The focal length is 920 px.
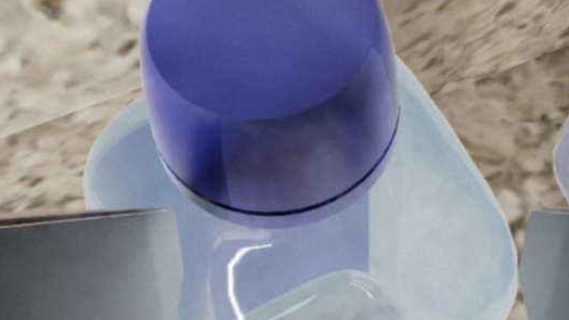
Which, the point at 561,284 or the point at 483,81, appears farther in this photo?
the point at 483,81

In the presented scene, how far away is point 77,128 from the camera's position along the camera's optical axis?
226 mm

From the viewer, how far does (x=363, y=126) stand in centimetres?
10.0

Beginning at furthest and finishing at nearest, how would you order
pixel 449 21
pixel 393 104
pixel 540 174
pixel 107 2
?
pixel 540 174, pixel 449 21, pixel 107 2, pixel 393 104

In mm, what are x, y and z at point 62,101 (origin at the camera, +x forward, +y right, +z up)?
(189, -45, 12)

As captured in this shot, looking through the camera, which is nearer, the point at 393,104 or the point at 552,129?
the point at 393,104

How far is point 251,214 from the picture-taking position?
0.353 feet

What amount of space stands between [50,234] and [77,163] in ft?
0.579

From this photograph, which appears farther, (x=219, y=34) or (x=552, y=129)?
(x=552, y=129)

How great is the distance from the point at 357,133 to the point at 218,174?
1.6 centimetres

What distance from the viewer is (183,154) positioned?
10.2 centimetres

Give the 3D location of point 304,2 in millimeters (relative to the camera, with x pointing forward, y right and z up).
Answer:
(100, 2, 17)

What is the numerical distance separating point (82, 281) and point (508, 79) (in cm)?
24.5

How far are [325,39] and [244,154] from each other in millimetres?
15

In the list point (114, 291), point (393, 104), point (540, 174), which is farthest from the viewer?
point (540, 174)

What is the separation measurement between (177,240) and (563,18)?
0.668ft

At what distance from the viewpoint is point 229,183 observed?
0.336 feet

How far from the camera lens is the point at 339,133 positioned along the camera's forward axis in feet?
0.321

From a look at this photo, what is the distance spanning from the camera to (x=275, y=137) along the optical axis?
9.5cm

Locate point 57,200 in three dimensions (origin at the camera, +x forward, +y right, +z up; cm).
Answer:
(25.4, -6.2, -1.1)

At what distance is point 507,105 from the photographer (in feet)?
0.974

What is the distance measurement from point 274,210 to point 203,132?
0.015 meters

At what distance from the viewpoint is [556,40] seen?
11.72 inches
